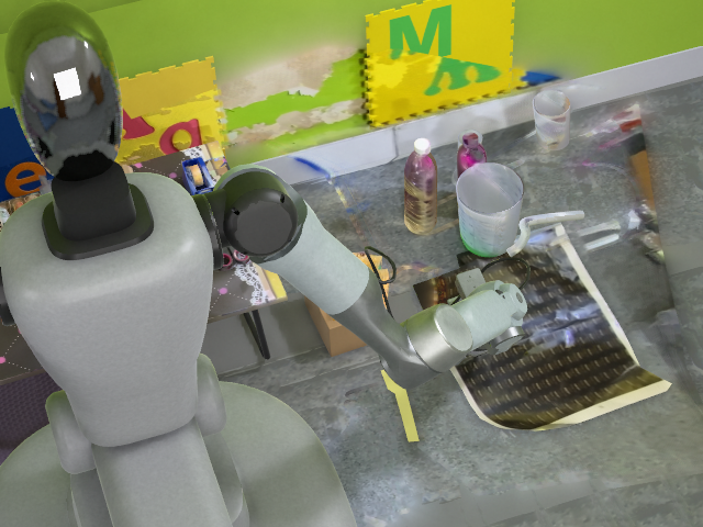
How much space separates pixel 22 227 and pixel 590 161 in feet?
4.982

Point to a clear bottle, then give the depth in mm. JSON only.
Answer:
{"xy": [425, 179], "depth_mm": 3336}

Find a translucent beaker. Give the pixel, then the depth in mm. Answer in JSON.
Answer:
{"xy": [549, 102], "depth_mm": 3591}

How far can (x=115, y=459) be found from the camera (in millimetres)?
2561

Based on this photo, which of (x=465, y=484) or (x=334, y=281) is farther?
(x=465, y=484)

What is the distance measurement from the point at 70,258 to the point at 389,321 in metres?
0.502

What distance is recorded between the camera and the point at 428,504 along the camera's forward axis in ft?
10.065

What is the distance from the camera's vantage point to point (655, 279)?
132.62 inches

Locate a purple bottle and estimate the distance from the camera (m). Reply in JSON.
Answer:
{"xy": [466, 155], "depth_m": 3.376}

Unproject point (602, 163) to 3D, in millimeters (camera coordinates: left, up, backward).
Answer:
(-489, 196, -3564)

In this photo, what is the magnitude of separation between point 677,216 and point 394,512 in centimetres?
84.7

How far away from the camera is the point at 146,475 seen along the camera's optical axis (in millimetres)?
2538

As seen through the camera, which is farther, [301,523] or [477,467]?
[477,467]

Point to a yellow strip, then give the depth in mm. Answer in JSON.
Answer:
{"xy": [409, 423], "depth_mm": 3174}

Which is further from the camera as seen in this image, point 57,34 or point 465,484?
point 465,484

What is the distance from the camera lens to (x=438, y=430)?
124.60 inches

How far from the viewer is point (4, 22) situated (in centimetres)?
305.1

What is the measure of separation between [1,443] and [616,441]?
1.064 m

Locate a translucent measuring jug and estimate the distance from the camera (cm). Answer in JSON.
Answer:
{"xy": [480, 188], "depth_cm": 342.1}

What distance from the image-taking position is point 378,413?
3194 mm

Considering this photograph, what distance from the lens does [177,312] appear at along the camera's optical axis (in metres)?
2.362

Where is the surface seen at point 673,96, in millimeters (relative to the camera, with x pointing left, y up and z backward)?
(-648, 337, -3677)
